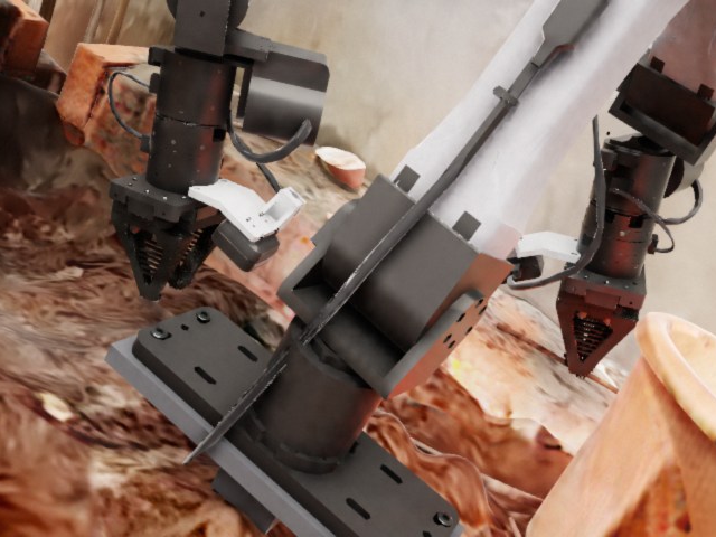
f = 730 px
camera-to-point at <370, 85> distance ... 82.7 cm
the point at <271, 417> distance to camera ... 37.5 cm
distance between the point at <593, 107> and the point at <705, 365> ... 28.8 cm
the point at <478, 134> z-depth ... 33.4 cm
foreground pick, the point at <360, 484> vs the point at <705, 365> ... The point at <360, 484>
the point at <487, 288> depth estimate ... 37.5 cm
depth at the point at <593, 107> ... 35.1 cm
